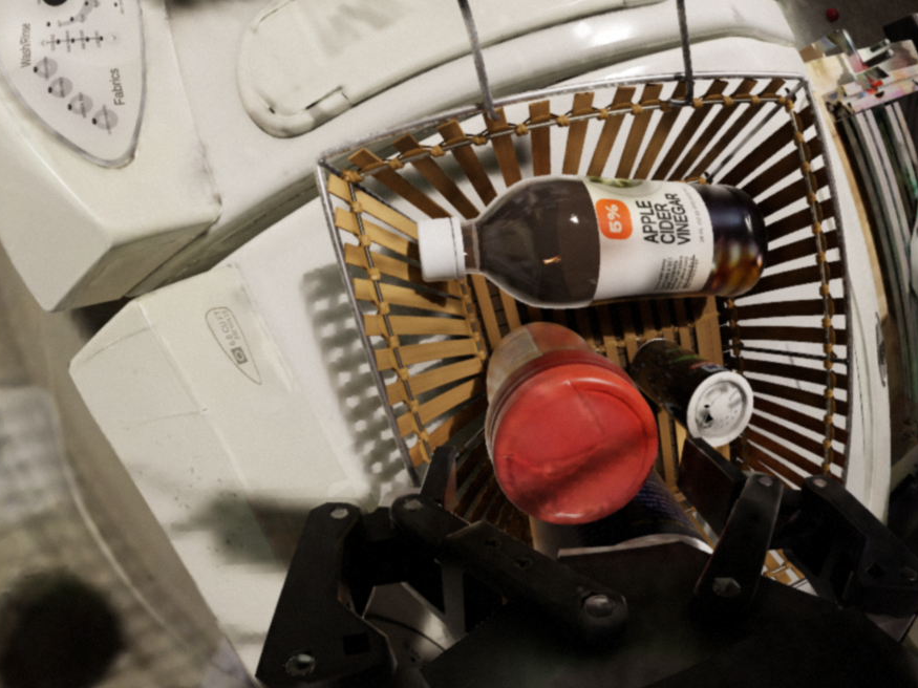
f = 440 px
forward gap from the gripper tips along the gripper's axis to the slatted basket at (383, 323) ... 41 millimeters
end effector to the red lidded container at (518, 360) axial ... 42 millimeters
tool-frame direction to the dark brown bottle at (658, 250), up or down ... up
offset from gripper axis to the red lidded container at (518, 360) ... left 16 millimeters, up 26 millimeters
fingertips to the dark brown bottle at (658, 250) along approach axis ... 49 millimeters
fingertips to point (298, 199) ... left 175 millimeters, up 122 millimeters, forward 172 millimeters
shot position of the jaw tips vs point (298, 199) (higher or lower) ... lower
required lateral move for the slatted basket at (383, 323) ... left
